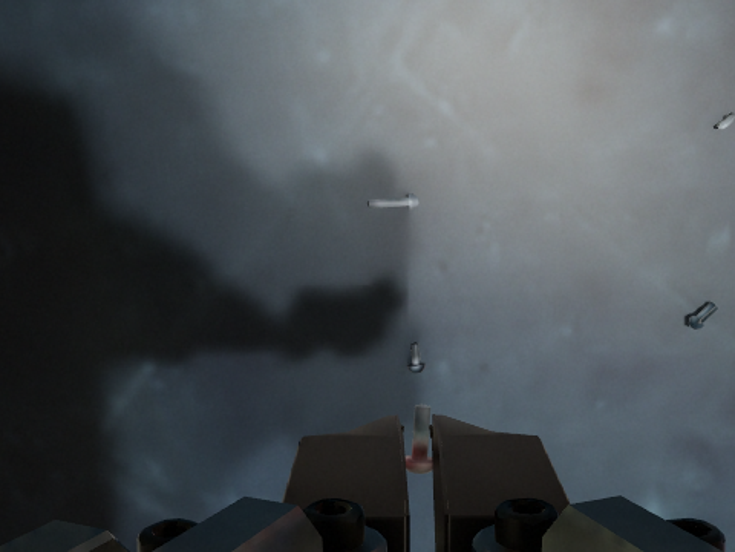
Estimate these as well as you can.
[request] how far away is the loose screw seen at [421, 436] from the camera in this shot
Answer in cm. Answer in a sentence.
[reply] The loose screw seen at [421, 436] appears at a camera distance of 14.1 centimeters.
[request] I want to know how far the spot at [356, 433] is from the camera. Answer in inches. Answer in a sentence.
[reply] Along the camera's viewing axis, the spot at [356, 433] is 4.5 inches out.
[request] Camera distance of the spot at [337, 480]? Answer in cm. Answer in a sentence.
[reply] The spot at [337, 480] lies at roughly 9.4 centimeters from the camera.
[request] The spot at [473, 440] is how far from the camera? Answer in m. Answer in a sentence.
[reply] Measured from the camera, the spot at [473, 440] is 0.107 meters away.
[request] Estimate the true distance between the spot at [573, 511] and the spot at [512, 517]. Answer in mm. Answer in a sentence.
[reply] Going straight from the spot at [573, 511] to the spot at [512, 517] covers 10 millimeters.
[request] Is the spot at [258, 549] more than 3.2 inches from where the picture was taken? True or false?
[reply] False
